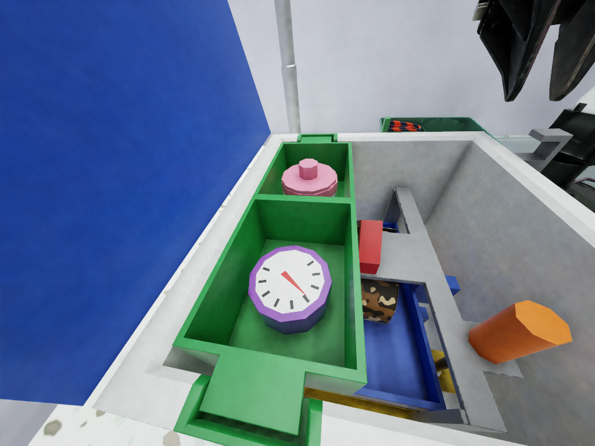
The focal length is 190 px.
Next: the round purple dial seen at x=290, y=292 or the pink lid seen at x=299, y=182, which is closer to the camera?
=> Closer: the round purple dial
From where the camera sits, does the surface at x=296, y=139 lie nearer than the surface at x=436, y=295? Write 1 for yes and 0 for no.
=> 0
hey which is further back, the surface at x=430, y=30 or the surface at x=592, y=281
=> The surface at x=430, y=30 is farther.
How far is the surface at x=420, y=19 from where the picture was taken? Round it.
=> About 19 inches.
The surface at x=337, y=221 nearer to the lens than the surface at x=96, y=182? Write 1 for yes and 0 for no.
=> 0
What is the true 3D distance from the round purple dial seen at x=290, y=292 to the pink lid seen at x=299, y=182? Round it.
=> Around 4 inches.
